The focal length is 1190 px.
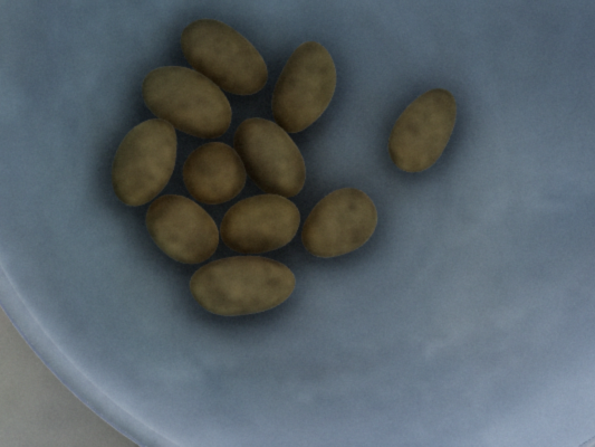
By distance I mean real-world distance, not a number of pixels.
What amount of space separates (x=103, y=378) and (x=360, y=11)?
0.376 feet

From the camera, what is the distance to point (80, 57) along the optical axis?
25.1 centimetres

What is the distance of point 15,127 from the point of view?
23.0 centimetres

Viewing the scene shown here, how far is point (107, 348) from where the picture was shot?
225mm

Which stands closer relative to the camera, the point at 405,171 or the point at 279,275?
the point at 279,275

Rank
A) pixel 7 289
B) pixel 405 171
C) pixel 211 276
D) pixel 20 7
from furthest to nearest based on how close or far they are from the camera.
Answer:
pixel 405 171, pixel 211 276, pixel 20 7, pixel 7 289

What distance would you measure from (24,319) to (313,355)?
0.088 metres

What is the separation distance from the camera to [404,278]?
27.0 centimetres

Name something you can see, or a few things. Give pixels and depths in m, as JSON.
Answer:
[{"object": "nut", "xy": [203, 108], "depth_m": 0.256}]

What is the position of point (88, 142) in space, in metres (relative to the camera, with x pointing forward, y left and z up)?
(0.254, 0.044, 0.017)

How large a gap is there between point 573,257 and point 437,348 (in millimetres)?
35

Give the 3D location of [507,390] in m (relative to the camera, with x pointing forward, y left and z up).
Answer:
(0.238, -0.042, -0.033)

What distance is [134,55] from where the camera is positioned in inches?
10.33

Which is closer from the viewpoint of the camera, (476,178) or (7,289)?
(7,289)

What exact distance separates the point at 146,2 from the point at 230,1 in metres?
0.021

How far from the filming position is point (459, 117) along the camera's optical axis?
0.278 metres

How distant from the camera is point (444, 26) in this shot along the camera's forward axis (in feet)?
0.908

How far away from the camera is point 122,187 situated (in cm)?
24.9
